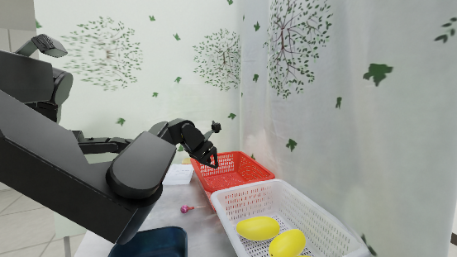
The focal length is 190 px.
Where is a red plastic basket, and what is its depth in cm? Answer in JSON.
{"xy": [238, 154], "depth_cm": 99.9}
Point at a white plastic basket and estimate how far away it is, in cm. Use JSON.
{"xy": [240, 252], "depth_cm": 37.9}
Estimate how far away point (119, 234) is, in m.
0.277
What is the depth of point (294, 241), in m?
0.472
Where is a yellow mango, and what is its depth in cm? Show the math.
Location: (253, 230)
Opposite edges: (236, 228), (279, 228)
Size in the image = 279 - 236 = 43 px
Real size ≈ 12.0 cm
Distance from the camera = focal length · real size / size in the image = 190 · 12.0 / 43 = 53.0 cm
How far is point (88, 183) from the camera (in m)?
0.267
